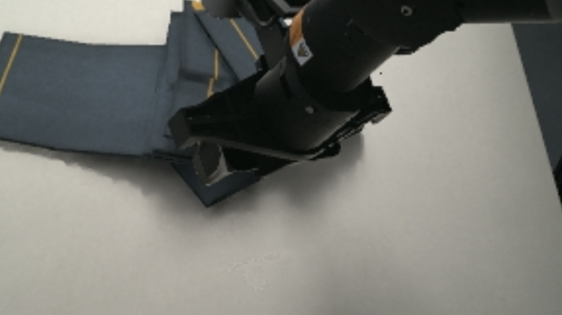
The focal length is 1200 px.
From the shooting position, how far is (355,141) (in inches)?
41.20

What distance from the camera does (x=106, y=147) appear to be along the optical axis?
1.00 meters

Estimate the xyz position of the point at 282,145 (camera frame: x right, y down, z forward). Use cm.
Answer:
(0.1, -0.7, 76.0)

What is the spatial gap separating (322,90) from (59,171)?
1.106ft

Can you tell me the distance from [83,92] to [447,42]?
34.7cm

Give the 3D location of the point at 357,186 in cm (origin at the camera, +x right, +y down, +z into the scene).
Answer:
(6.4, 2.5, 101.6)

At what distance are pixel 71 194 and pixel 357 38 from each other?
374 mm

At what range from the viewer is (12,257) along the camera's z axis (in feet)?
3.06

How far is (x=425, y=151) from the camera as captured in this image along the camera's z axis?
105.0cm

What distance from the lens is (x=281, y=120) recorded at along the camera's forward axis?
746 mm

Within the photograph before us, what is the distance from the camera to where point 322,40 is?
700 mm

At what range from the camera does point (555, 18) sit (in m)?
0.62

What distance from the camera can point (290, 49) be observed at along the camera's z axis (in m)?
0.72

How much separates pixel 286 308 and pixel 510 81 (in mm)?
332

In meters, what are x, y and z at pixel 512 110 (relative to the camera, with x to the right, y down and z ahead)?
(0.209, -0.043, 1.092)

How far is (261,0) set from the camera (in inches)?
29.59

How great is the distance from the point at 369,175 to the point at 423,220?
0.06m

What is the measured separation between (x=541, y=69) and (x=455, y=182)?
1.21 metres
